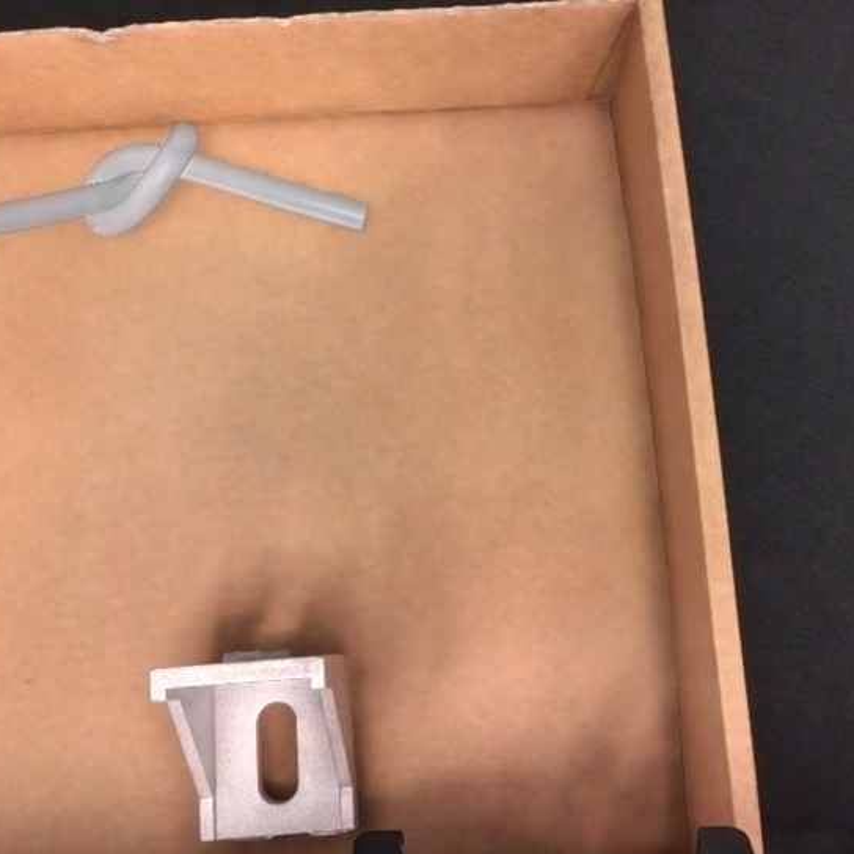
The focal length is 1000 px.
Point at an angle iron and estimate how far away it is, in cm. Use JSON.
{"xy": [325, 793], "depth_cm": 22.8}
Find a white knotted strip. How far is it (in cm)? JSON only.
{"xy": [145, 176], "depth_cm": 24.3}
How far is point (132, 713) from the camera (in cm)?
23.7
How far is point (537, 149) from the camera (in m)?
0.266
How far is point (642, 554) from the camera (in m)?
0.245
